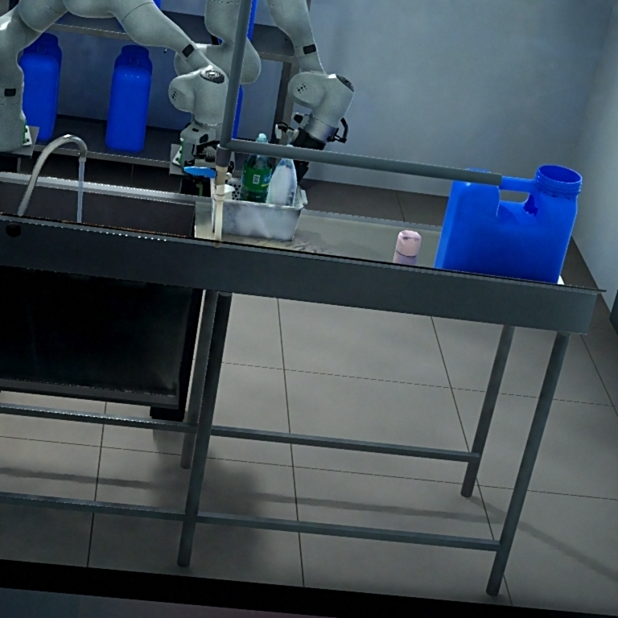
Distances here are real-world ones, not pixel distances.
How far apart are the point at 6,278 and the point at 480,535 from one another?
5.724ft

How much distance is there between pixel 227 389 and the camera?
5.181 meters

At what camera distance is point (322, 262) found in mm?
3848

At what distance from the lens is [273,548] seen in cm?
441.6

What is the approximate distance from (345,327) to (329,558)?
148.3 centimetres

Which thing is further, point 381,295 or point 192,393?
point 192,393

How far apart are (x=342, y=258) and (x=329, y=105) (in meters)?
0.561

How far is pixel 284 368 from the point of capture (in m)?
5.370

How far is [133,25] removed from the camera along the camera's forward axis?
403.2 cm

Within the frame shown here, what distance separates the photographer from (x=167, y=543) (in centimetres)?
435.3

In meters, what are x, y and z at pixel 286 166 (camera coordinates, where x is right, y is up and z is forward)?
(-0.061, 0.397, 4.114)

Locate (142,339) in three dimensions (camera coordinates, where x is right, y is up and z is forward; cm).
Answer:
(-44.1, -8.0, 393.6)

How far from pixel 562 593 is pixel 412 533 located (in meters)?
0.536

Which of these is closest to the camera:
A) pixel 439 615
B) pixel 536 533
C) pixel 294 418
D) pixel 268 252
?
pixel 268 252

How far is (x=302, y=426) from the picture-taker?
5.043 metres

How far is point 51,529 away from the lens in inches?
170.24

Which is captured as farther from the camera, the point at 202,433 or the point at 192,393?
the point at 192,393
